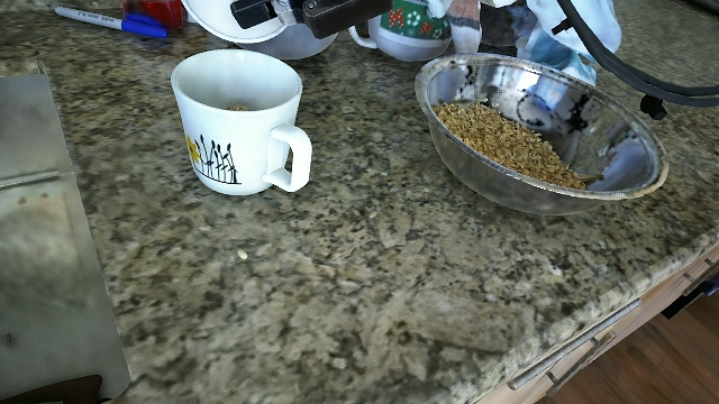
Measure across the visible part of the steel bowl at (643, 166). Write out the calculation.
True span ~ 21.8 cm
Edge pixels: (418, 100), (663, 182)
Span in the image = sqrt((663 - 418)**2 + (182 - 100)**2) = 258 px
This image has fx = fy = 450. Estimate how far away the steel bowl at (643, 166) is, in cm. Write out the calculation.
Distance = focal length * true span / span in the image = 450 * 21.8 / 258 = 38.0 cm
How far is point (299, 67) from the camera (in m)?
0.558
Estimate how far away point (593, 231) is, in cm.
42.9
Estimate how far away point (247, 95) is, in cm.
40.0
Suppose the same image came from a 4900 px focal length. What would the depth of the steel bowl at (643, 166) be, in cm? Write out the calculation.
Distance = focal length * true span / span in the image = 4900 * 21.8 / 258 = 414.0 cm
